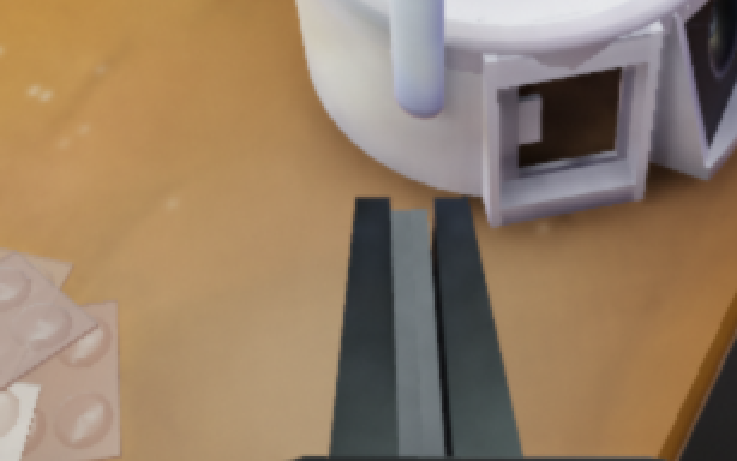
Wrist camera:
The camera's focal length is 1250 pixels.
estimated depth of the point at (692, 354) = 25 centimeters
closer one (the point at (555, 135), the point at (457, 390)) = the point at (457, 390)
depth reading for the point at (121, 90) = 30 centimeters
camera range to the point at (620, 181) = 27 centimeters
